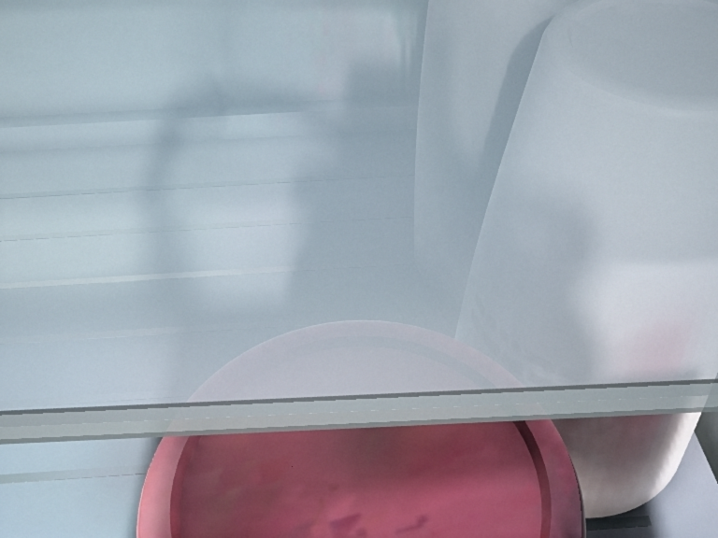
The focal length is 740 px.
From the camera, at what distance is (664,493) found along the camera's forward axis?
0.716 feet

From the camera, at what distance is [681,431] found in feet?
0.64

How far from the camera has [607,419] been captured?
0.18 meters

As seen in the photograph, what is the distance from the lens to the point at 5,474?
227 millimetres

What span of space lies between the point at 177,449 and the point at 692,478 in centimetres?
17.6

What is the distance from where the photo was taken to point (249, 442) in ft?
0.35

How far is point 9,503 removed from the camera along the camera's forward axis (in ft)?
0.72

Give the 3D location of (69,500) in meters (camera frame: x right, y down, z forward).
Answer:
(-0.087, 0.069, 0.221)

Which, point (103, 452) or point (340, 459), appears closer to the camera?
point (340, 459)

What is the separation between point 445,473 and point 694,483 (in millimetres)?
152

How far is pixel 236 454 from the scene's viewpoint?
10.5 cm

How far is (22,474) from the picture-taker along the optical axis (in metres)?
0.23

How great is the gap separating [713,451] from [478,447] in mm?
161

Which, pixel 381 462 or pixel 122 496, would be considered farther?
pixel 122 496

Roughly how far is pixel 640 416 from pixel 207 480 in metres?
0.12

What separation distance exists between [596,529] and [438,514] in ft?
0.44

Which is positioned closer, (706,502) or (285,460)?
(285,460)

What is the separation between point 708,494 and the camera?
218 millimetres

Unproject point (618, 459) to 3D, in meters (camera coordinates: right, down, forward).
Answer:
(0.068, 0.050, 0.192)

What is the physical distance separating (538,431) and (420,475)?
0.02m

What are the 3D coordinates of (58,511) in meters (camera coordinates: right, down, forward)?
(-0.089, 0.072, 0.218)
